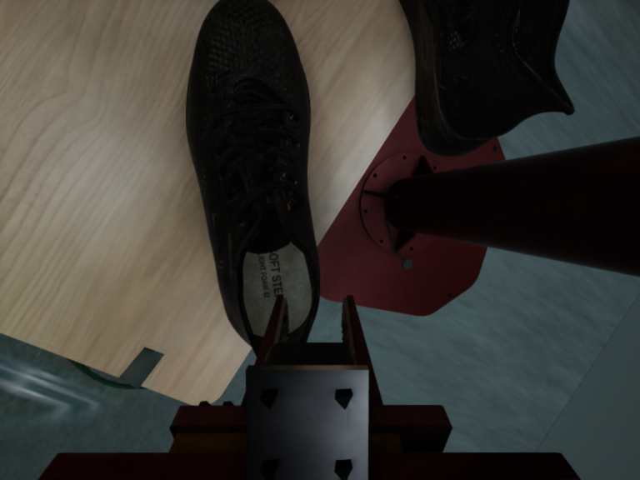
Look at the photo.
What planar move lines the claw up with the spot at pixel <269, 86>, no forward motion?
left: 3.1 cm; up: 12.4 cm
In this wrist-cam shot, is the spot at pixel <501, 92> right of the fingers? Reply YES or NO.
YES
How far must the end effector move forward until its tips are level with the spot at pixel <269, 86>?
8.3 cm
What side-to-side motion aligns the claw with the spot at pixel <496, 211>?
right: 22.3 cm
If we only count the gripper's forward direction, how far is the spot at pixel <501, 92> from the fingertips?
9.9 cm
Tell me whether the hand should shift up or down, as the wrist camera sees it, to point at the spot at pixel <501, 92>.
up
